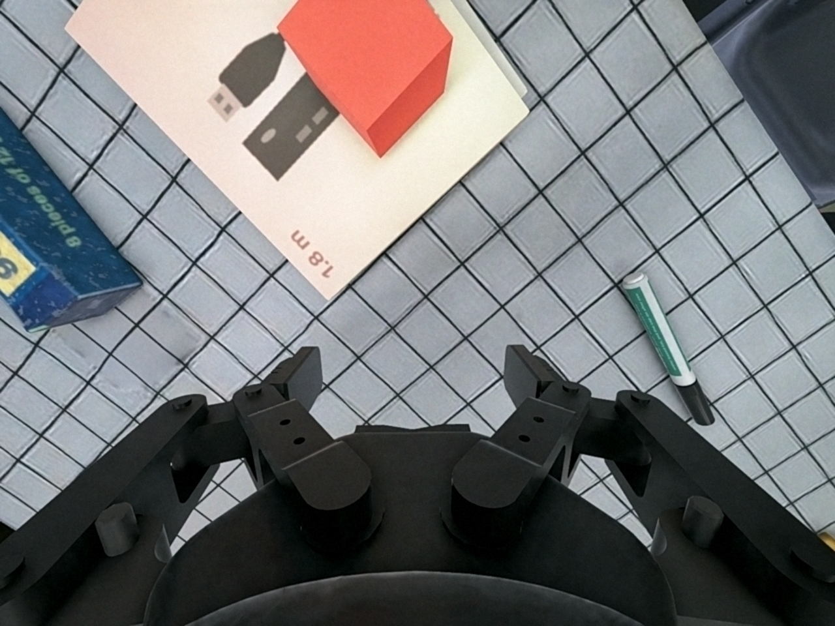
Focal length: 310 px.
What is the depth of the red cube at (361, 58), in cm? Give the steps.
Actual size ≈ 5.7 cm
Edge pixels: (322, 93), (426, 2)
Apparent size = √((426 − 322)² + (93 − 2)²) = 138 px
Distance from the camera = focal length × actual size / apparent size = 310 × 5.7 / 138 = 12.8 cm
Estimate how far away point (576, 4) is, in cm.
20.2
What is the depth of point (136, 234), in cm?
23.8
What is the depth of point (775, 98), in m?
0.337
